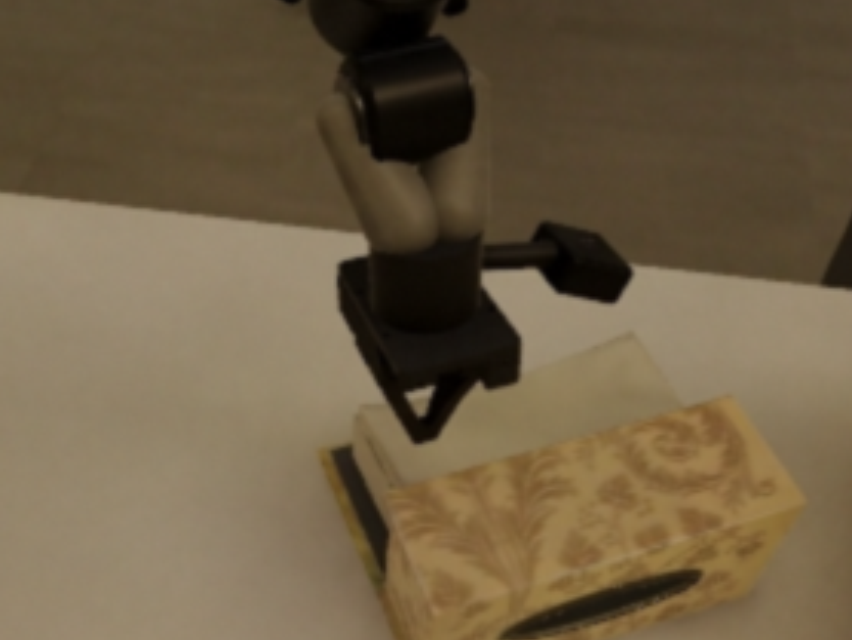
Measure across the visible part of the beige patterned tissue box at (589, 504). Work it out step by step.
Actual size ≈ 26.5 cm
Edge pixels: (367, 574), (768, 449)
Size in the image = √((768 - 367)² + (574 - 449)²) = 420 px
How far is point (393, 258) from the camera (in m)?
0.542
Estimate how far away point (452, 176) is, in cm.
53.4
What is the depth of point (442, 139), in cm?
52.8
